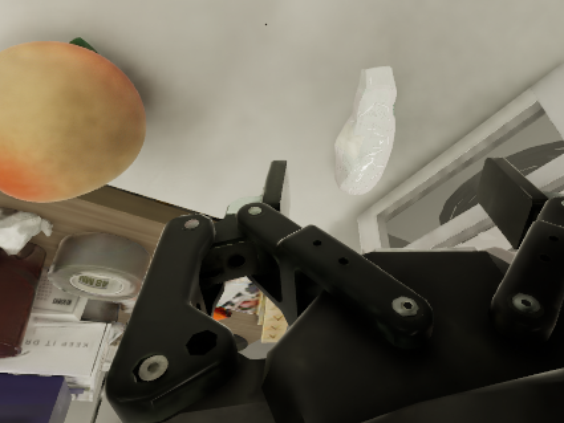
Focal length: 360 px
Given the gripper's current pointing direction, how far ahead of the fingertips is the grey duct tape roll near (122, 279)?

201 millimetres

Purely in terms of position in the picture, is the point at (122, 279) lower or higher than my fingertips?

Lower

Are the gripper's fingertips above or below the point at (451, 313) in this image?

Above

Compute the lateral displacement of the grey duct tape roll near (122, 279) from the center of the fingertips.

Left 286 millimetres

